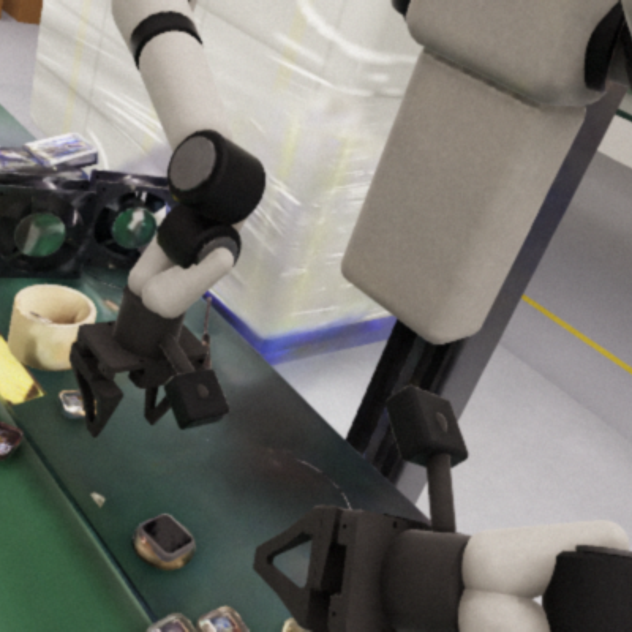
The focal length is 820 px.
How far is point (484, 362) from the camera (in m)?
1.087
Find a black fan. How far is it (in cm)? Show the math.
Position in the image: (21, 223)
Edge pixels: (32, 277), (41, 175)
Size in the image = √((41 - 32)² + (277 - 175)²) = 102 px
Actual size ≈ 12.8 cm
Distance from the camera = focal length × actual size / size in the image = 820 × 12.8 / 102 = 102.9 cm
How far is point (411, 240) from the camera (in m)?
0.881
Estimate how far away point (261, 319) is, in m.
2.179
